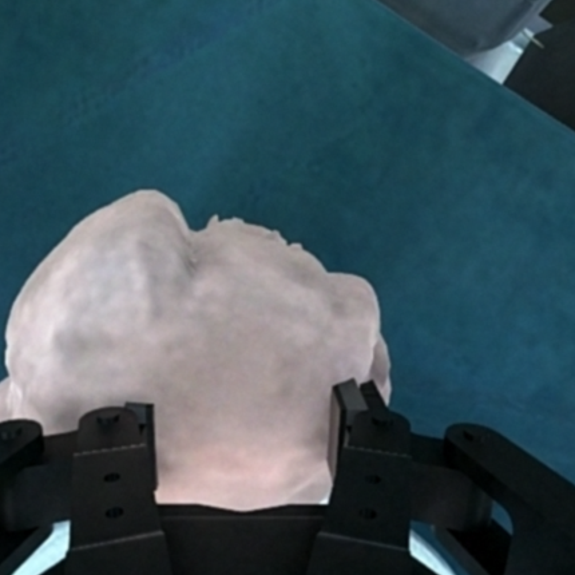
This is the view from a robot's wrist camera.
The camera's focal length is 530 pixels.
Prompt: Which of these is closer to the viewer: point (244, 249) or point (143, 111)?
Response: point (244, 249)

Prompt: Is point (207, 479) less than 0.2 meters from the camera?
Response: yes

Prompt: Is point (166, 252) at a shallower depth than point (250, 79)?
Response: yes

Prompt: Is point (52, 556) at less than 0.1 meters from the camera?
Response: no

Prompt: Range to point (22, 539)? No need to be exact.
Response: 0.10 meters

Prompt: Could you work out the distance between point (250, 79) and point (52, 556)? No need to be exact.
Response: 0.23 meters

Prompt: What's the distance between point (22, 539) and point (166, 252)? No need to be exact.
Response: 0.07 meters

